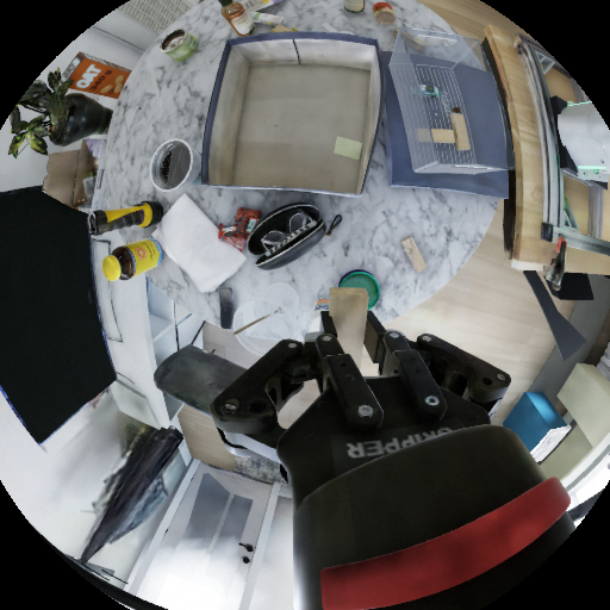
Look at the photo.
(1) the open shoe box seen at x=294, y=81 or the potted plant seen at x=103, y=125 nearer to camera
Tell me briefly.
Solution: Looks like the open shoe box.
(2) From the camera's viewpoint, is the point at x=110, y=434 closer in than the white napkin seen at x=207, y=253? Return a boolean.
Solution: False
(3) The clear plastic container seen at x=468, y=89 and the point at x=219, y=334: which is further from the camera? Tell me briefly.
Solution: The point at x=219, y=334 sits farther back.
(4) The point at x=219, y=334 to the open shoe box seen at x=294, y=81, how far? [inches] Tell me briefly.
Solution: Roughly 57.2 inches.
